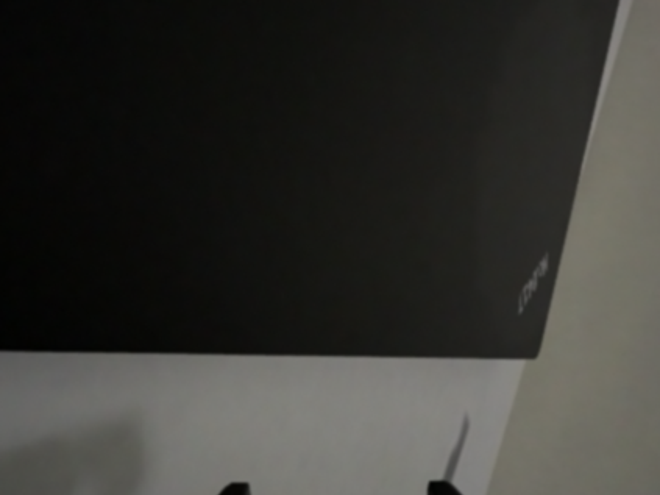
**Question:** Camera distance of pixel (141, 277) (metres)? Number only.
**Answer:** 0.120

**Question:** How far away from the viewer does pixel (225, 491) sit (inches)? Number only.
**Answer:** 4.1

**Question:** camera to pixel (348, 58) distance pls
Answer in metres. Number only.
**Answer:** 0.157

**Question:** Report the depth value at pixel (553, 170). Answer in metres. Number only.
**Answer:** 0.294

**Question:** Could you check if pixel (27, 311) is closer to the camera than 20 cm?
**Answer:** Yes

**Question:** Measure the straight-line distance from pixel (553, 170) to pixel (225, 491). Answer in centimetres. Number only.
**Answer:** 22.3

